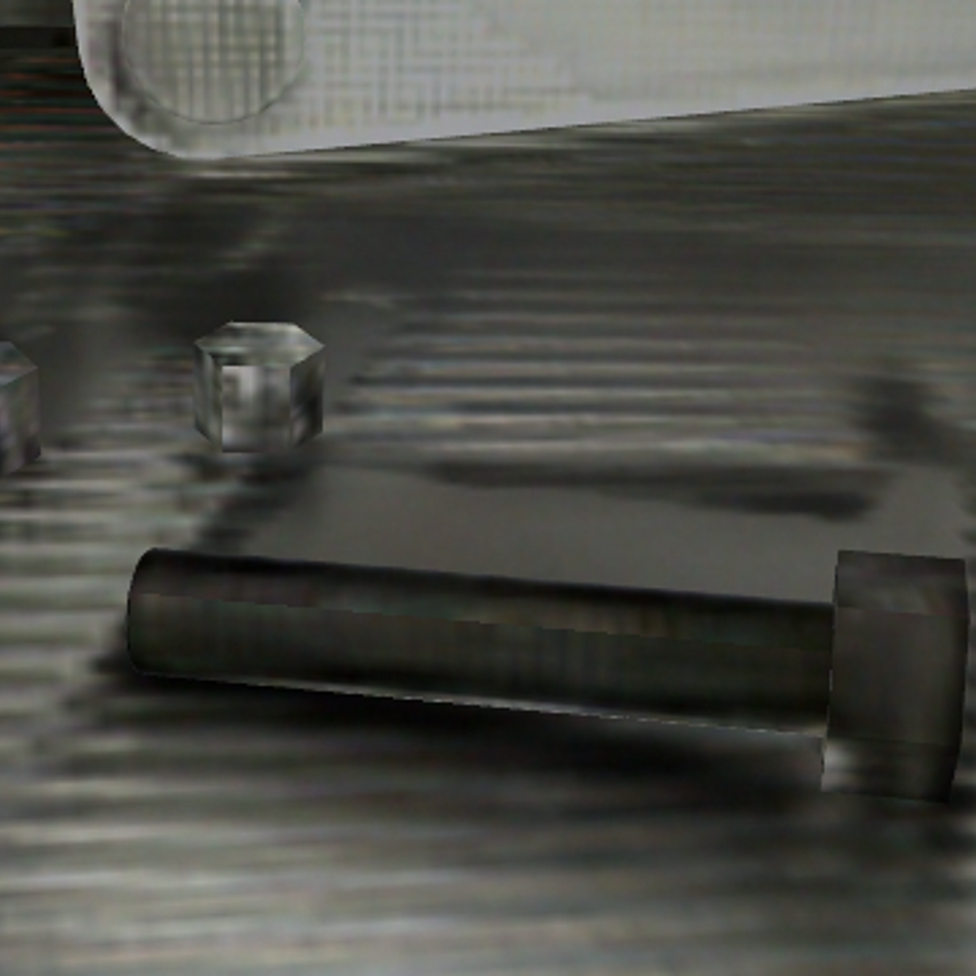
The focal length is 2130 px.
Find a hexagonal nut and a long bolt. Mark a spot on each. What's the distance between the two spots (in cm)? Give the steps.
Hexagonal nut: pixel (261, 399), depth ≈ 22.0 cm
Long bolt: pixel (879, 657), depth ≈ 16.2 cm
Offset across the image ≈ 5.5 cm
Depth offset = 22.0 - 16.2 = 5.8 cm
Distance = √(offset across the image² + depth offset²) = √(5.5² + 5.8²) = 8.0 cm
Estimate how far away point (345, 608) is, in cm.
17.3
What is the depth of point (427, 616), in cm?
17.2
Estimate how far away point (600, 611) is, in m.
0.170
